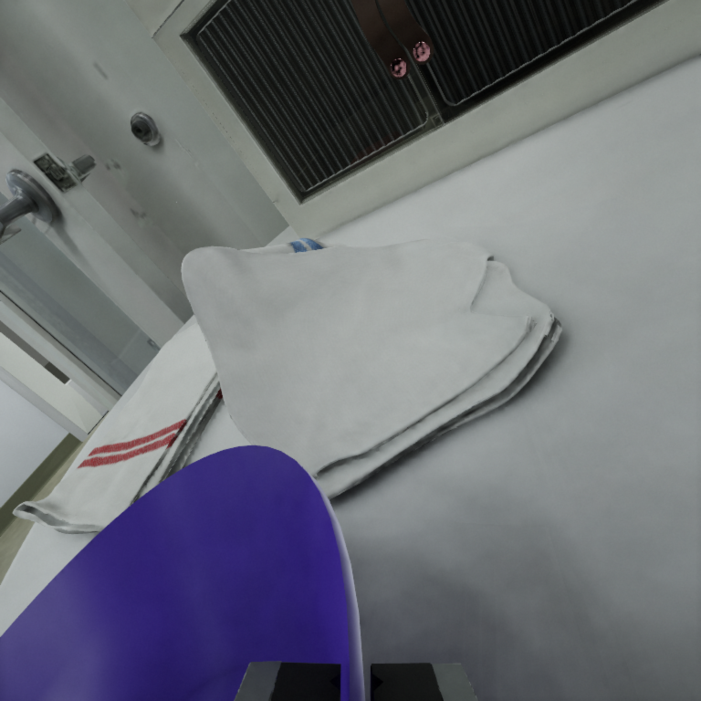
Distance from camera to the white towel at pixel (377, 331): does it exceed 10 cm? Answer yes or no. yes
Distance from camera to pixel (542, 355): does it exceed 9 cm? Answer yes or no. yes
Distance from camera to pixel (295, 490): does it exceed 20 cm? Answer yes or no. no
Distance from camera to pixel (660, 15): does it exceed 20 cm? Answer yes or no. yes
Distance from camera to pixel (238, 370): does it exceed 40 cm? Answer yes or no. no
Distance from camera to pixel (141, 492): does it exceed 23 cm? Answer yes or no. yes
